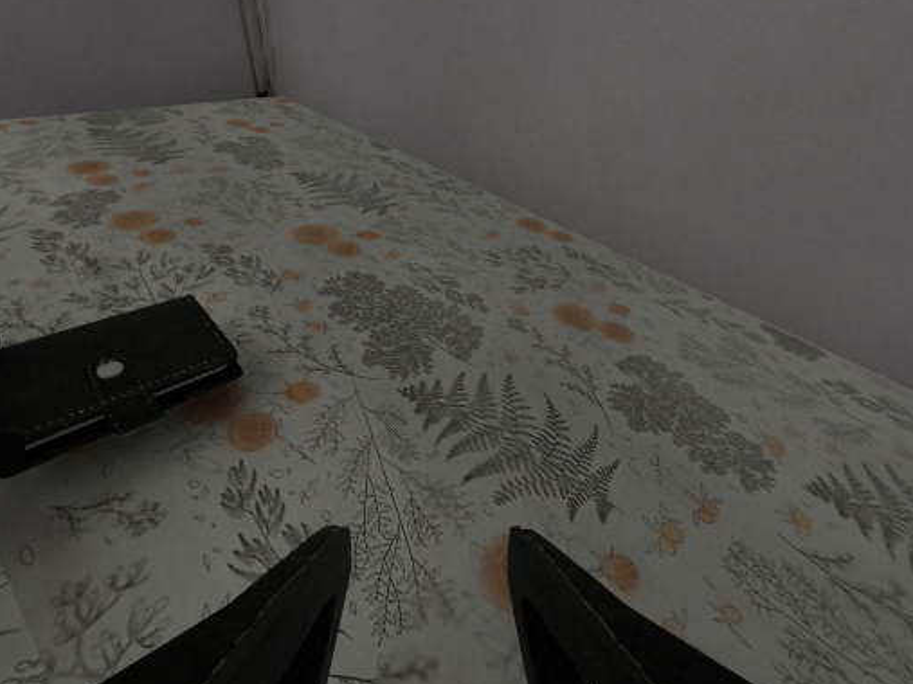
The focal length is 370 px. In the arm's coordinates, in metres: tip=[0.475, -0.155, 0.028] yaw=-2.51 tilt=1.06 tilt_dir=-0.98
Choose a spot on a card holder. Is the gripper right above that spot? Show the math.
Card holder: at (107, 360)
Going straight down, the gripper lands at: (404, 623)
Gap right in the image: about -0.156 m
Gap up in the image: about 0.100 m
Image right, in the arm's axes = (cos(yaw), sin(yaw)) = (cos(-2.51), sin(-2.51)) = (-0.807, -0.590)
Image up, in the arm's axes = (-sin(yaw), cos(yaw)) = (0.590, -0.807)
Move = gap right * image right + gap up * image up = -0.156 * (-0.807, -0.590) + 0.100 * (0.590, -0.807) = (0.185, 0.011) m
Target = tip + move = (0.475, -0.155) + (0.185, 0.011) = (0.660, -0.144) m
Distance to move = sqrt(0.185^2 + 0.011^2) = 0.185 m
Lined up (within 0.02 m)? 0.185 >= 0.02, so no
